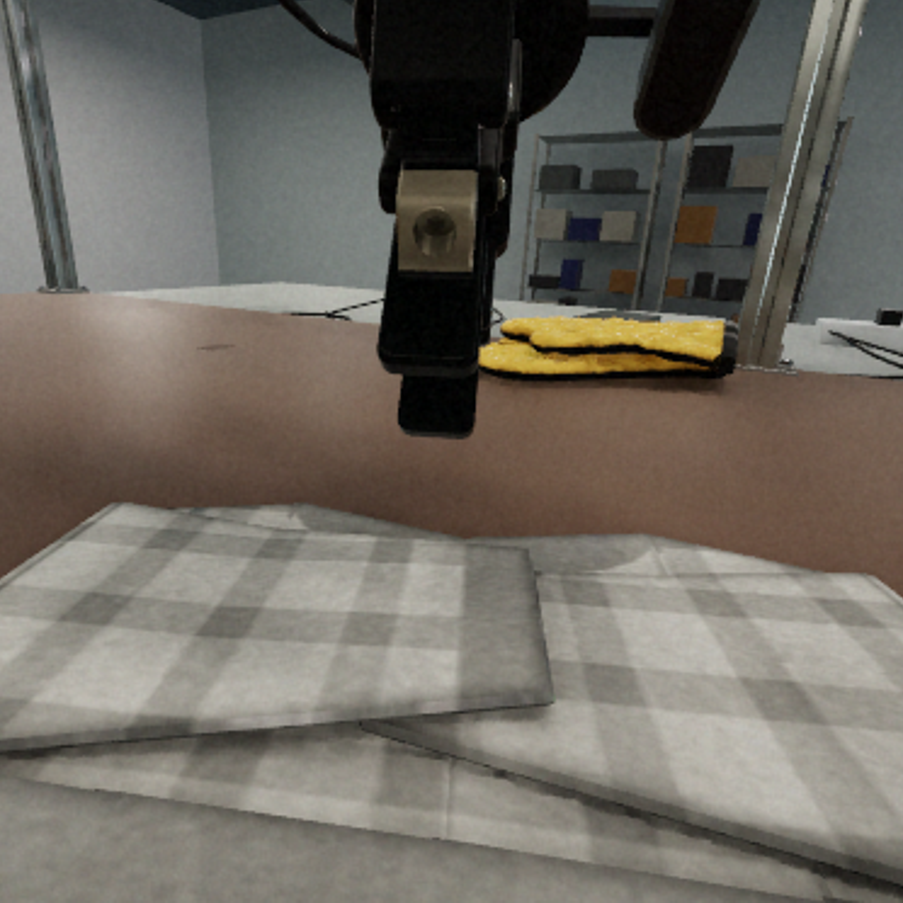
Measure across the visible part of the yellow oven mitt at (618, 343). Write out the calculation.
Actual size ≈ 19.5 cm
Edges: (517, 341), (737, 347)
Size in pixels = √((737 − 517)² + (347 − 341)²) = 220 px
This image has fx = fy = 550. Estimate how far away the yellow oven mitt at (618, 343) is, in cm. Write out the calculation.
Distance = focal length × actual size ÷ size in pixels = 550 × 19.5 ÷ 220 = 48.8 cm
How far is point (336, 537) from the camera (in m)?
0.197
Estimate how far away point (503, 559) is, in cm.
17.9
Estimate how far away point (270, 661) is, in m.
0.138
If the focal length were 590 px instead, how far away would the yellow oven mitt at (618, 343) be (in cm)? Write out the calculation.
Distance = focal length × actual size ÷ size in pixels = 590 × 19.5 ÷ 220 = 52.3 cm
